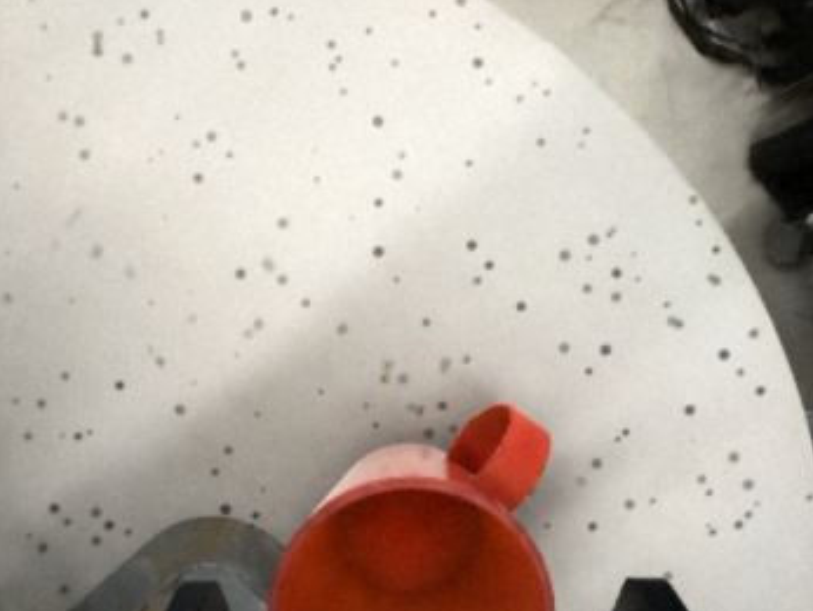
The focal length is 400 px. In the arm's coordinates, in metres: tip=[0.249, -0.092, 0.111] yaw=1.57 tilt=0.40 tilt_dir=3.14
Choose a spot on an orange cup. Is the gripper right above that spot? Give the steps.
Orange cup: pixel (367, 569)
Spot straight below the gripper: (415, 508)
Gap right in the image ~ -0.014 m
Gap up in the image ~ -0.019 m
Image right, in the arm's axes = (cos(yaw), sin(yaw)) = (cos(1.57), sin(1.57)) = (0.001, 1.000)
Image up, in the arm's axes = (-sin(yaw), cos(yaw)) = (-1.000, 0.001)
Move = gap right * image right + gap up * image up = -0.014 * (0.001, 1.000) + (-0.019) * (-1.000, 0.001) = (0.019, -0.014) m
Target = tip + move = (0.249, -0.092) + (0.019, -0.014) = (0.268, -0.106) m
Length of the move = sqrt(0.019**2 + (-0.014)**2) = 0.024 m
Lined up (within 0.02 m)? 0.024 >= 0.02, so no
